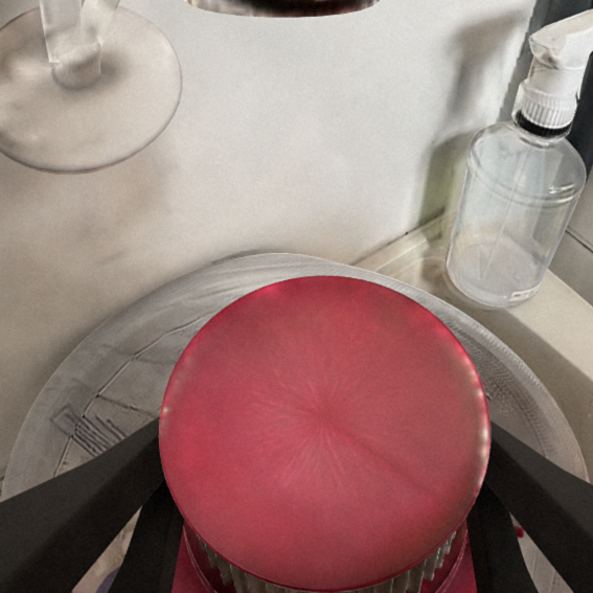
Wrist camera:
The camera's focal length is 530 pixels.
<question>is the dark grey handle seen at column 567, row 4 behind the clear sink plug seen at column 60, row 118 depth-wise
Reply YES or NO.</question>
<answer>YES</answer>
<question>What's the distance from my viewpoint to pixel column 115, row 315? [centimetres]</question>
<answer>26.7</answer>
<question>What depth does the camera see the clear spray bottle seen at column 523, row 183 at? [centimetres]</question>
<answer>28.4</answer>
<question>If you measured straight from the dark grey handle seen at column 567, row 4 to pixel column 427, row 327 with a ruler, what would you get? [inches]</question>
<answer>12.8</answer>
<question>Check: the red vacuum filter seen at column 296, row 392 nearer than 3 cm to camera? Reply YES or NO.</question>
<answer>NO</answer>
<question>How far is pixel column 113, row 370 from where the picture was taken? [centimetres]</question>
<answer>26.0</answer>
